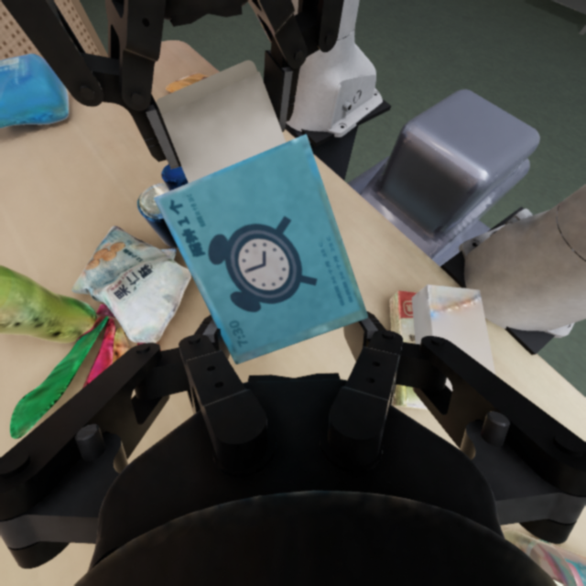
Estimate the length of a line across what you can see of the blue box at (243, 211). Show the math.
Real size ≈ 6.8 cm
Endpoints: (173, 237), (323, 183)
Apparent size = √((323 − 173)² + (237 − 183)²) = 159 px
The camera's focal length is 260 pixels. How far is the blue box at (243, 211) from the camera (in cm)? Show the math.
Distance from the camera = focal length × real size / apparent size = 260 × 6.8 / 159 = 11.1 cm
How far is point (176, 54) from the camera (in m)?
0.630
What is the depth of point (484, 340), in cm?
28.9
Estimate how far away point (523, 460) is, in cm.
6.5
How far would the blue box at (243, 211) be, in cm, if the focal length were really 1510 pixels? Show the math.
Distance from the camera = focal length × real size / apparent size = 1510 × 6.8 / 159 = 64.6 cm
